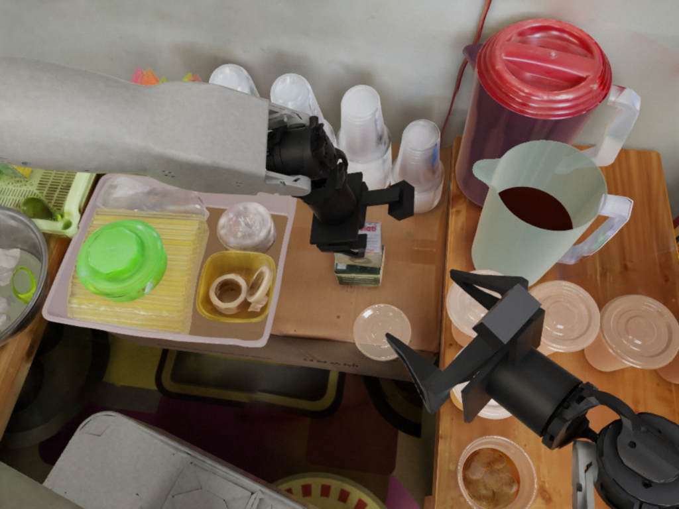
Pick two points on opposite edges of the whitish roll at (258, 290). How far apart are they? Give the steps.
Physical span ≈ 7.6 cm
Opposite edges: (255, 311), (263, 266)
Apparent span = √((263 − 255)² + (311 − 266)²) = 46 px
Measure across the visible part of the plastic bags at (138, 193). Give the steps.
Physical span ≈ 19.0 cm
Opposite edges: (101, 189), (202, 202)
Apparent span = √((202 − 101)² + (202 − 189)²) = 102 px
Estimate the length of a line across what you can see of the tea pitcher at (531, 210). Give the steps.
Physical span ≈ 18.7 cm
Opposite edges: (474, 238), (603, 175)
Apparent span = √((603 − 474)² + (238 − 175)²) = 144 px
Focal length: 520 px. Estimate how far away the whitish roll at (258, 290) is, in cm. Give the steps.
Depth = focal length × physical span ÷ apparent span = 520 × 7.6 ÷ 46 = 85.9 cm
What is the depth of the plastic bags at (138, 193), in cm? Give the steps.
Depth = focal length × physical span ÷ apparent span = 520 × 19.0 ÷ 102 = 96.9 cm
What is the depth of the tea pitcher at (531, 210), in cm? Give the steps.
Depth = focal length × physical span ÷ apparent span = 520 × 18.7 ÷ 144 = 67.5 cm
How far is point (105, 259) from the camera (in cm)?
78.5
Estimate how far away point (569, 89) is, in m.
0.625
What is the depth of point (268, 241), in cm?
89.8
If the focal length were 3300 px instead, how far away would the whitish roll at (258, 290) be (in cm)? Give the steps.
Depth = focal length × physical span ÷ apparent span = 3300 × 7.6 ÷ 46 = 545.2 cm
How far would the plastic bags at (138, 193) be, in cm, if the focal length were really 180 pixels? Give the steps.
Depth = focal length × physical span ÷ apparent span = 180 × 19.0 ÷ 102 = 33.5 cm
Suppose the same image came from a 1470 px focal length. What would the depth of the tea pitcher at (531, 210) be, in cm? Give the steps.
Depth = focal length × physical span ÷ apparent span = 1470 × 18.7 ÷ 144 = 190.9 cm
